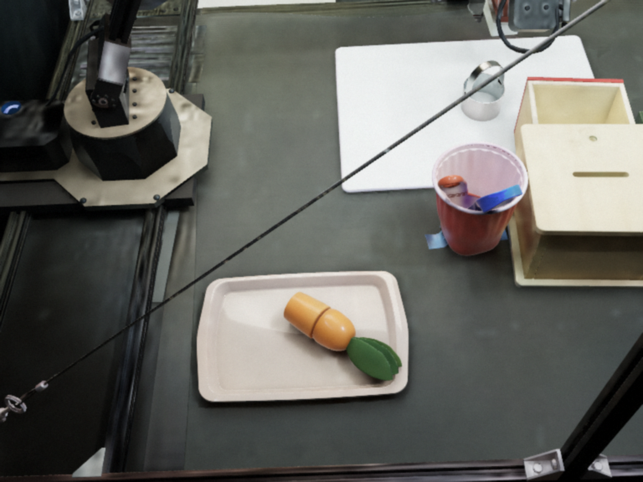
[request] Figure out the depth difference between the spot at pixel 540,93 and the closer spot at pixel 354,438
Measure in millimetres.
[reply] 154
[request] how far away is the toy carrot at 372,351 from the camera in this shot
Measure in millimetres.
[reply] 711
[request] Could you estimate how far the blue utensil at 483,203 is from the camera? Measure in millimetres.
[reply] 686
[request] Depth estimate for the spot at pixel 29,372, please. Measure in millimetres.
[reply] 751
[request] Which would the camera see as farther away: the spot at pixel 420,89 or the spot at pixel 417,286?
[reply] spot at pixel 420,89
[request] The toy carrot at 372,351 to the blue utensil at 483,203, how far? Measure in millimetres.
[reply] 186
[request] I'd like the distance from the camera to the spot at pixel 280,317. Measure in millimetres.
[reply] 772
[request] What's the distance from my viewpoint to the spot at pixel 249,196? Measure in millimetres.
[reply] 879
